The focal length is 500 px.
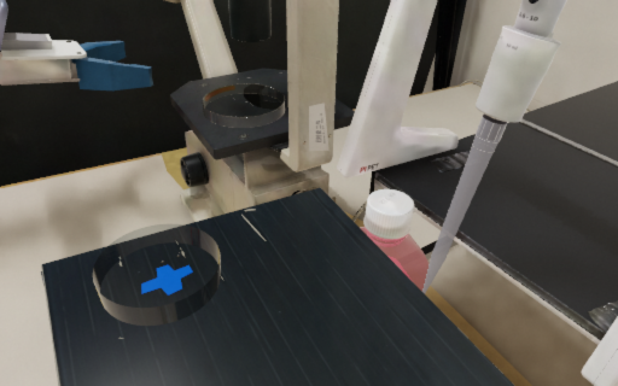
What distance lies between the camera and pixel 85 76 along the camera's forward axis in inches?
23.87

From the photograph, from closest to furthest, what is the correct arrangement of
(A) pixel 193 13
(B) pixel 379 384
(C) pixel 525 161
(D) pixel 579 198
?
(B) pixel 379 384 → (D) pixel 579 198 → (C) pixel 525 161 → (A) pixel 193 13

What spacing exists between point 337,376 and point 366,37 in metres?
0.874

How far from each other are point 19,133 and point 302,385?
0.762 metres

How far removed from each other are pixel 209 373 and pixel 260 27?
36.8cm

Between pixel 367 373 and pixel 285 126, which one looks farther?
pixel 285 126

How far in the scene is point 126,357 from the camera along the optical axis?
319mm

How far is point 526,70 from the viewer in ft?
1.036

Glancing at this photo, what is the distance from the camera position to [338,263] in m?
0.399

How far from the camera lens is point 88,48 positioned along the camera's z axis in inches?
26.02

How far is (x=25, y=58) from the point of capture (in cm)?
56.7

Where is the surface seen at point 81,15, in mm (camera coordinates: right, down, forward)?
(-365, -286, 801)

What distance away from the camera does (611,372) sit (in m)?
0.296

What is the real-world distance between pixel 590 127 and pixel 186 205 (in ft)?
1.787

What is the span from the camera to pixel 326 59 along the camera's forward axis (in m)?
0.450

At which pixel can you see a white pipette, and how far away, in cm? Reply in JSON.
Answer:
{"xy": [530, 48], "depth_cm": 31.0}

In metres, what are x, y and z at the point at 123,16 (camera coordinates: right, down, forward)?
(-0.308, -0.294, 0.830)

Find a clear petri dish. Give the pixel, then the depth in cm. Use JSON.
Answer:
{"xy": [162, 279], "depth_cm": 37.6}

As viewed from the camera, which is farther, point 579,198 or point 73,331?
point 579,198
